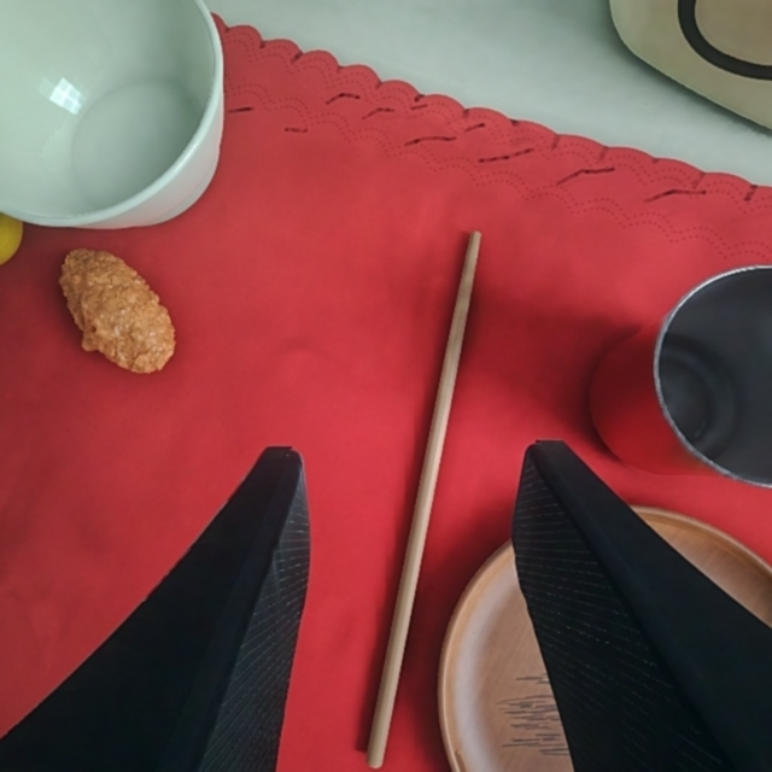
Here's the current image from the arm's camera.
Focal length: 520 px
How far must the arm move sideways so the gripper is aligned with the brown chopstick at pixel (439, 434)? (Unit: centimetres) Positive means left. -1.9
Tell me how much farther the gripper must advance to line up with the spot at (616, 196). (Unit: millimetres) 194
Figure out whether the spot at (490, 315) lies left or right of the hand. right
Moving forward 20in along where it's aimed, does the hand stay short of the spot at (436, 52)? no
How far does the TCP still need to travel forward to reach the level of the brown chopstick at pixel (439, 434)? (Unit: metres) 0.122
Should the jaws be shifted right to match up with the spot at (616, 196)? yes
